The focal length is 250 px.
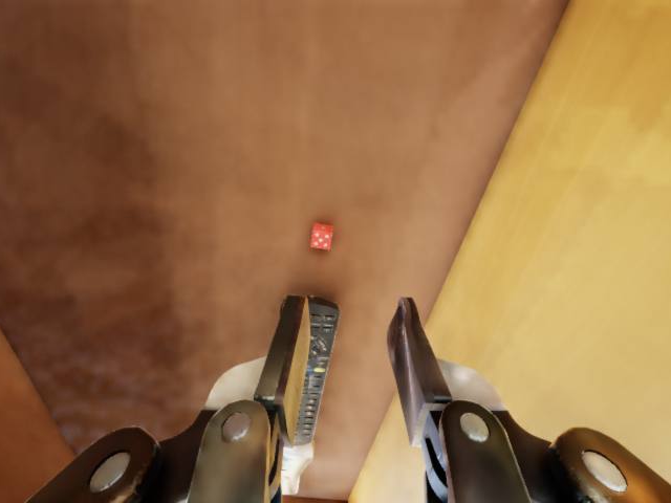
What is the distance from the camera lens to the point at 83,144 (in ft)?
0.56

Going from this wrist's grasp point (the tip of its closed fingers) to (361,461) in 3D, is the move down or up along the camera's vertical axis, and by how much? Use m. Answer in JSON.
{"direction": "down", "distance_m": 0.281}

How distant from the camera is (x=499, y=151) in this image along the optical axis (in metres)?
0.17

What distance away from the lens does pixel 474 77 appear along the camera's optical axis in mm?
148

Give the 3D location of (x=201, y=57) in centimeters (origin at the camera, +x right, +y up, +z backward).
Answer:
(-7.9, 11.5, -14.8)

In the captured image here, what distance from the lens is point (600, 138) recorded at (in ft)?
0.34

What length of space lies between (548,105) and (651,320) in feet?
0.39

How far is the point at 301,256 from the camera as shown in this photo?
0.21m

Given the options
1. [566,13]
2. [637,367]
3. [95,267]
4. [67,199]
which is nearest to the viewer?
[637,367]

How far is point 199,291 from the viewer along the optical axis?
0.23 m

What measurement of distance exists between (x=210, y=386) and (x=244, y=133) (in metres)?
0.27

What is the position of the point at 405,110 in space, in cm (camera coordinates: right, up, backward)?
(4.5, 9.0, -15.7)

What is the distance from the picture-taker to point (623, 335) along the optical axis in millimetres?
86

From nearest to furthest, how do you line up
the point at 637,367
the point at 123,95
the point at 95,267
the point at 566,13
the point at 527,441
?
the point at 527,441
the point at 637,367
the point at 566,13
the point at 123,95
the point at 95,267

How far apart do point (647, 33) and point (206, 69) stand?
0.21 metres

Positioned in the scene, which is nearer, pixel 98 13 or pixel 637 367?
pixel 637 367

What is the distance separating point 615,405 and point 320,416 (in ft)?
0.97

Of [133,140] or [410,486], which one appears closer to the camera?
[133,140]

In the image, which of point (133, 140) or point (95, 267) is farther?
point (95, 267)

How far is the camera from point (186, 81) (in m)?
0.15

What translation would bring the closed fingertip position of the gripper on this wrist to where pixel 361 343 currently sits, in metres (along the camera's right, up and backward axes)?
(0.021, -0.069, -0.159)

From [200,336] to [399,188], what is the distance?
23.5 cm

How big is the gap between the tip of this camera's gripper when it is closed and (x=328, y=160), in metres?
0.12

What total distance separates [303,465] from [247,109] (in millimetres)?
406

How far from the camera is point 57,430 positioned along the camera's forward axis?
0.33m

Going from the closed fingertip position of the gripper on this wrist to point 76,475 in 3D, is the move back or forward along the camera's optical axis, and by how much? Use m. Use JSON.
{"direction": "back", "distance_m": 0.050}

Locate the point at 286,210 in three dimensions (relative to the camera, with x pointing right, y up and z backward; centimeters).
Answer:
(-3.7, 3.2, -18.9)
